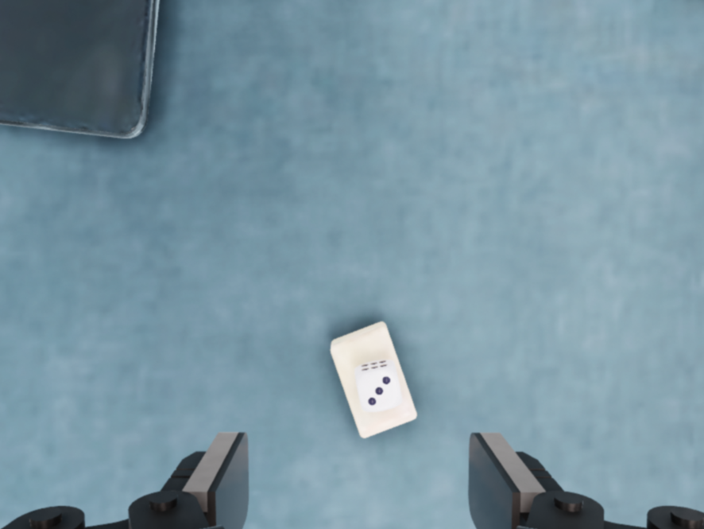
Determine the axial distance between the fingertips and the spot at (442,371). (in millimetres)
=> 119 millimetres in the pointing direction.
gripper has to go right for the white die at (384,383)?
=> yes
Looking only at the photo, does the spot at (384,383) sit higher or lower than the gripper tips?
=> In the photo, the spot at (384,383) appears higher than the gripper tips.
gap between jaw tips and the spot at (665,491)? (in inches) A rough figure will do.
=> Close to 8 inches.
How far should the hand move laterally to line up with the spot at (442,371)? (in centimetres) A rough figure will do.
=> Just about 4 centimetres to the right.
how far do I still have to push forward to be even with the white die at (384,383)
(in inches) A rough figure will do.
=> 3 inches from the fingertips.
